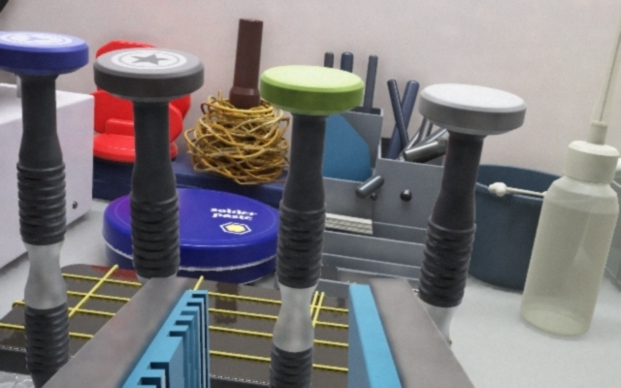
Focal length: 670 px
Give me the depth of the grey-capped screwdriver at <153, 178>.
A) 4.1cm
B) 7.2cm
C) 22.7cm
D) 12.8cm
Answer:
D
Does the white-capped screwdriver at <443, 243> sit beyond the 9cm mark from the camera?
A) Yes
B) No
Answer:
A
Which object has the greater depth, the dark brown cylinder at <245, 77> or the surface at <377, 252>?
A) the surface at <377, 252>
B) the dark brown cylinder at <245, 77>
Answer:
B
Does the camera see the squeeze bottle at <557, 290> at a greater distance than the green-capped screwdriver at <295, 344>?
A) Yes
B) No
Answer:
A
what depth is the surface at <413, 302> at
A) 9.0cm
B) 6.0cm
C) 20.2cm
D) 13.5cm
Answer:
A
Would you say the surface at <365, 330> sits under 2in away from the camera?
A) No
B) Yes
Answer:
A
